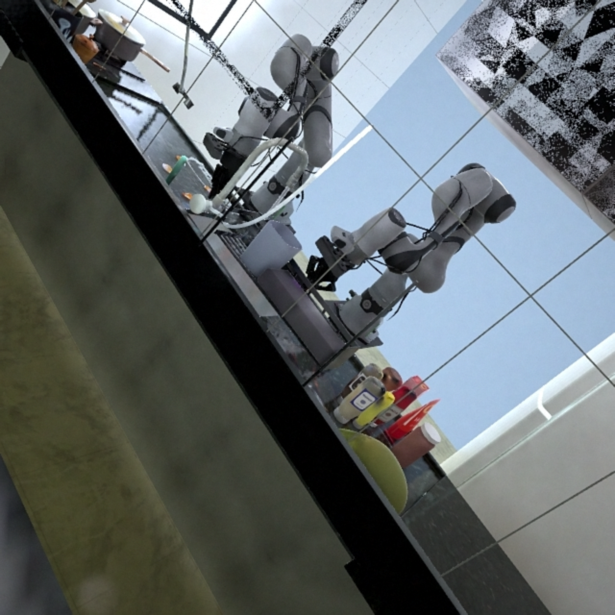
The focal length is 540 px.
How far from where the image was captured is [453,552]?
1411 millimetres

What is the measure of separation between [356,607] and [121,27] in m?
2.261

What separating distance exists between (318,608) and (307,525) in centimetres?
26.9

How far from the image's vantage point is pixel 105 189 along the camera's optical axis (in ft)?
7.559

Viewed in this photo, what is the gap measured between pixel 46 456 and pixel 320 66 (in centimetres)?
165.4

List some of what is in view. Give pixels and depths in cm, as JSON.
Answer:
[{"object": "pale squeeze bottle", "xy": [370, 389], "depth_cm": 144.5}, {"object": "grey dish rack", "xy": [332, 363], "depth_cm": 122.1}]

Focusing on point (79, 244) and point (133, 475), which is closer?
point (133, 475)

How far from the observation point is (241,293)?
1330mm

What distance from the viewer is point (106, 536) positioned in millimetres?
1879

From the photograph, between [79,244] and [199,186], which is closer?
[199,186]

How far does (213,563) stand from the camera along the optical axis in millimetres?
2009

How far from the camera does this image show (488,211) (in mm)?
1692

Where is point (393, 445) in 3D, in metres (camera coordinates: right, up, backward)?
(0.256, -0.411, -1.622)

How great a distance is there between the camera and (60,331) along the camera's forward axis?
2.388 metres

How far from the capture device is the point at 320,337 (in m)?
1.211

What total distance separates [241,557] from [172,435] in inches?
20.40

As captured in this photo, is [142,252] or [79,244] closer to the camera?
[142,252]

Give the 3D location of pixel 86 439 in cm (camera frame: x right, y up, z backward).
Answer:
(-85.2, -50.8, -209.4)
